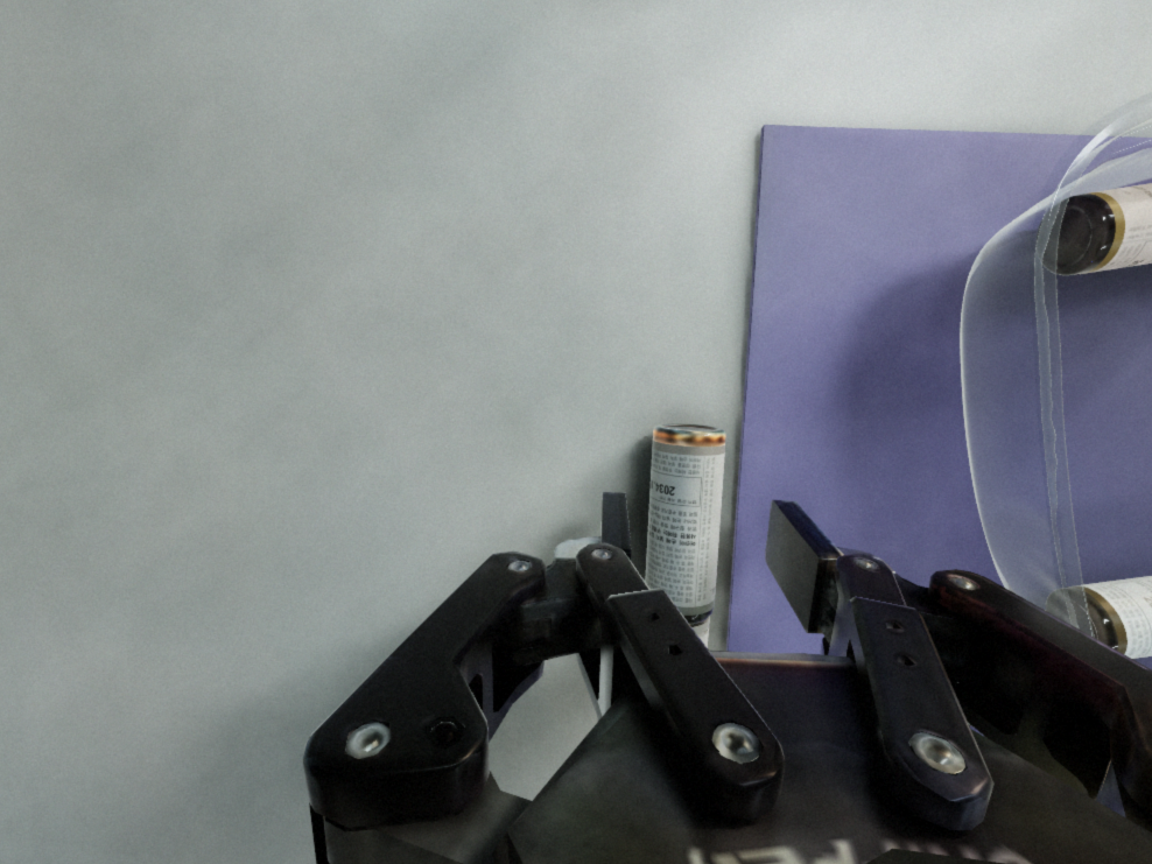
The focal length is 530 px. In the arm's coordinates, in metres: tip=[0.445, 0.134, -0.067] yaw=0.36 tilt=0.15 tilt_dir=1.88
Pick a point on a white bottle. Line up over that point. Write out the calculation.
White bottle: pixel (1142, 231)
Going straight down, the gripper lands at: (683, 504)
Gap right in the image ≈ 0.123 m
Gap up in the image ≈ 0.091 m
Image right, in the arm's axes = (cos(yaw), sin(yaw)) = (cos(0.36), sin(0.36)) = (0.936, 0.352)
Image up, in the arm's axes = (-sin(yaw), cos(yaw)) = (-0.352, 0.936)
Move = gap right × image right + gap up × image up = 0.123 × (0.936, 0.352) + 0.091 × (-0.352, 0.936) = (0.083, 0.128) m
Goal = tip + move = (0.445, 0.134) + (0.083, 0.128) = (0.528, 0.262) m
Length of the move = √(0.083² + 0.128²) = 0.153 m
Lined up before the move (within 0.02 m)? 0.153 ≥ 0.02, so no
